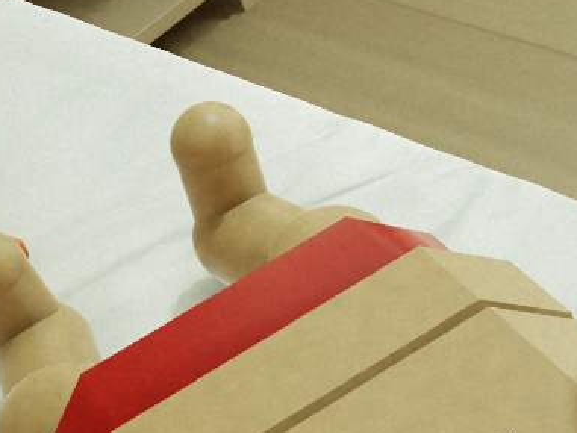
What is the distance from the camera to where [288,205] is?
1.958ft

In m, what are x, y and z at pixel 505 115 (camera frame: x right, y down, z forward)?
(0.184, -0.086, 1.653)

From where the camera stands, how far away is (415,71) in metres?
1.743

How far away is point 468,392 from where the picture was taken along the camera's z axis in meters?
0.431

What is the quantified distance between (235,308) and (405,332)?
5.6cm

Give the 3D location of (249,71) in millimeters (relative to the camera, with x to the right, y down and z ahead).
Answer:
(-37, -135, 1824)

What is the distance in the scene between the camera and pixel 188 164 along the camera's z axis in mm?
597

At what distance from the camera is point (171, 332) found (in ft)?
1.612

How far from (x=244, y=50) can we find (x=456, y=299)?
1412 millimetres

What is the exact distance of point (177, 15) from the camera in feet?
6.062

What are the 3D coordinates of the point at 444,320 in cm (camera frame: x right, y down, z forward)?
(3.6, 2.4, 45.2)

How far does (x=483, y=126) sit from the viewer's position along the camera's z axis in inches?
64.97

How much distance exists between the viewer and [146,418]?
457 mm

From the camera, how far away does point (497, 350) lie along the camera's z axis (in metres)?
0.439
